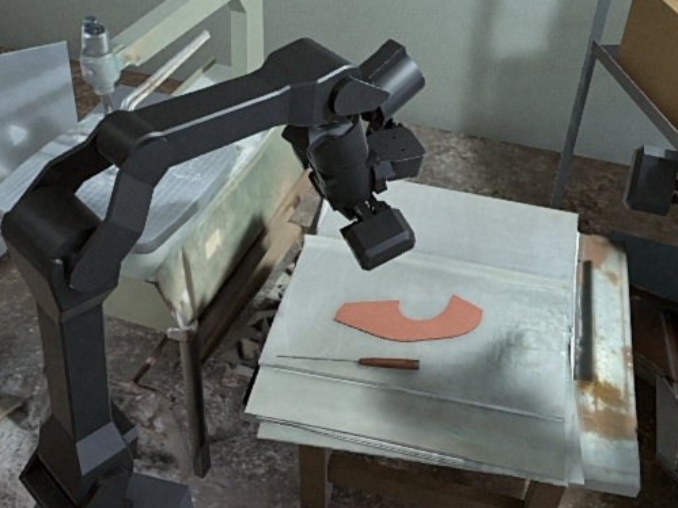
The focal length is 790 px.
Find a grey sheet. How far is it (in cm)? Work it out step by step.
Location: (508, 338)
Opposite edges: (282, 298), (564, 350)
Apparent size = √((564 - 282)² + (350 - 298)²) = 287 px
True size ≈ 35.0 cm
Depth = focal length · true size / apparent size = 790 · 35.0 / 287 = 96.3 cm
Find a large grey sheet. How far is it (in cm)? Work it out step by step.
Location: (473, 421)
Opposite edges: (253, 387), (563, 449)
Apparent size = √((563 - 253)² + (449 - 387)²) = 316 px
True size ≈ 34.9 cm
Depth = focal length · true size / apparent size = 790 · 34.9 / 316 = 87.2 cm
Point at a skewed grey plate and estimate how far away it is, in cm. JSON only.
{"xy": [302, 435], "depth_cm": 84.7}
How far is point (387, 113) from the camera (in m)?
0.765
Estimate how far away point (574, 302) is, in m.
1.045
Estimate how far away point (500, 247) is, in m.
1.074
